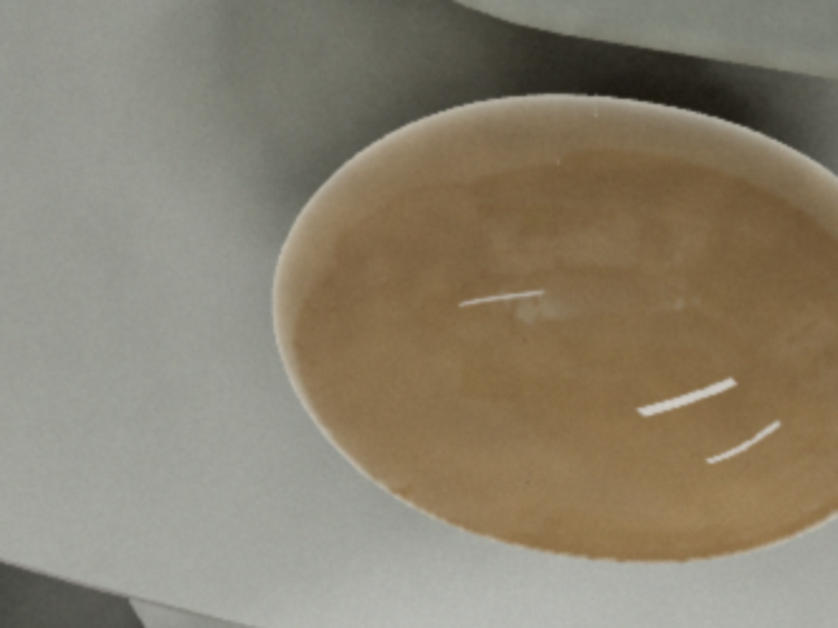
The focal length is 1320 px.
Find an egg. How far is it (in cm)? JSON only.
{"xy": [689, 322], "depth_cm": 10.6}
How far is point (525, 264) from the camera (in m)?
0.108
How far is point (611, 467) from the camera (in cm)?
10.8
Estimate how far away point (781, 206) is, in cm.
11.1
